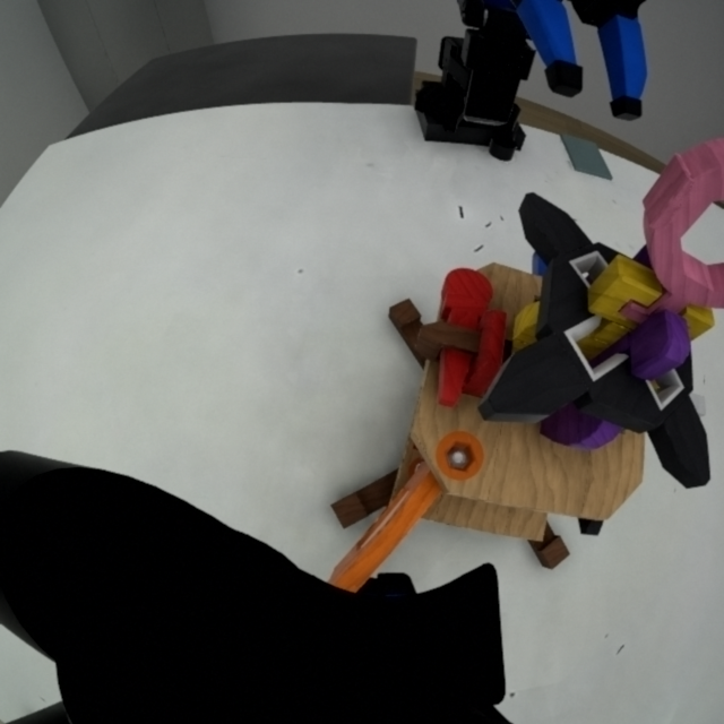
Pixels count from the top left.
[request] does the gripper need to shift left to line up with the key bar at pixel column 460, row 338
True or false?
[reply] False.
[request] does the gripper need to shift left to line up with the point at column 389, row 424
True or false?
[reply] False.
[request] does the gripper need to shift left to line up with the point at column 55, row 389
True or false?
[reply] True.
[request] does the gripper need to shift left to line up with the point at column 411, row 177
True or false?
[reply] False.
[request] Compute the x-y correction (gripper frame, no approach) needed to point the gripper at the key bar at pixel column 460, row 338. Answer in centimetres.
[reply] right: 3.6 / up: 8.4
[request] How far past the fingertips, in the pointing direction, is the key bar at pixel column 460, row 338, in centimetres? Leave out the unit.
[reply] 1.4
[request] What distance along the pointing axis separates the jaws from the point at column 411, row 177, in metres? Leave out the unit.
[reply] 0.217
